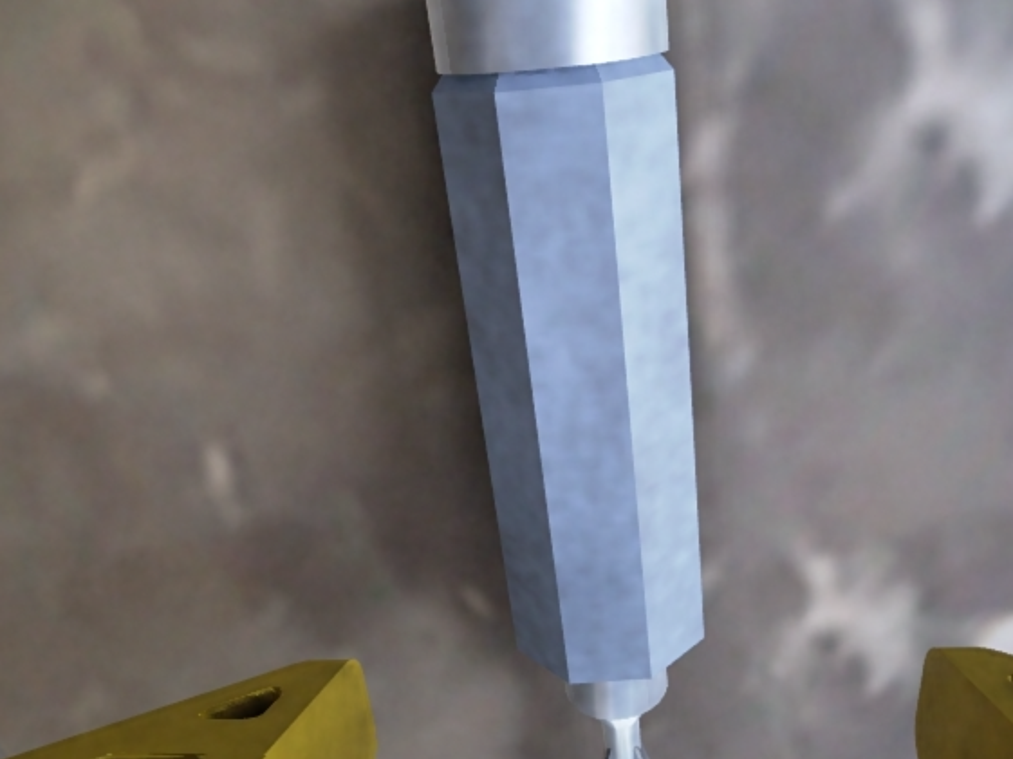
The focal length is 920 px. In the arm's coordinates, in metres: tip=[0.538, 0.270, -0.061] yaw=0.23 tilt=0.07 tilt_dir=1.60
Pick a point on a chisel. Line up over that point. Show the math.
Chisel: pixel (584, 37)
Where the gripper would land: (632, 530)
Offset right in the picture ≈ -0.004 m
Offset up in the picture ≈ 0.063 m
Picture right, in the arm's axes = (cos(yaw), sin(yaw)) = (cos(0.23), sin(0.23)) = (0.974, 0.228)
Picture up, in the arm's axes = (-sin(yaw), cos(yaw)) = (-0.228, 0.974)
Move = offset right * picture right + offset up * picture up = -0.004 * (0.974, 0.228) + 0.063 * (-0.228, 0.974) = (-0.018, 0.060) m
Goal = tip + move = (0.538, 0.270) + (-0.018, 0.060) = (0.520, 0.330) m
Distance to move = sqrt((-0.018)^2 + 0.060^2) = 0.063 m
Lined up before moving (within 0.02 m)? 0.063 >= 0.02, so no
